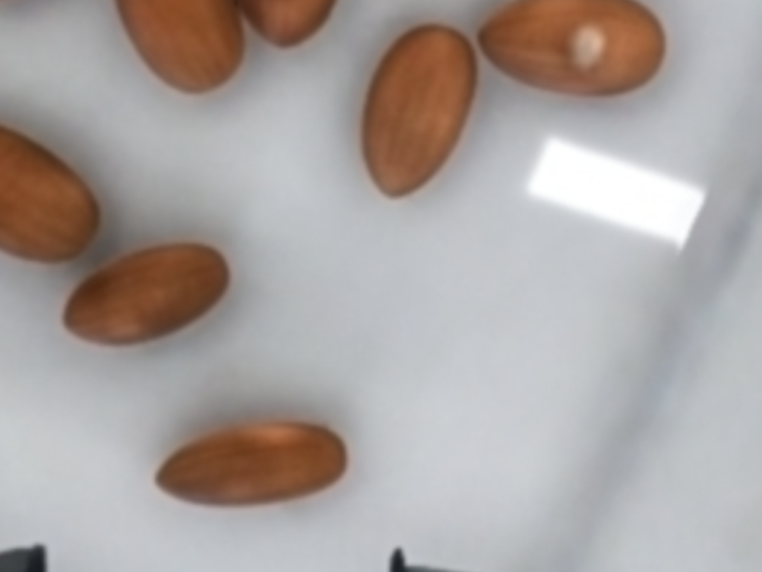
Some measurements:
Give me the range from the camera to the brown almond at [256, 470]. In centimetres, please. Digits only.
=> 21
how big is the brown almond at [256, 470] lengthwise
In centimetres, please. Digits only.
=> 2
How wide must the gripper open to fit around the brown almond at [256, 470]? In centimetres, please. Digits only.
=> 1
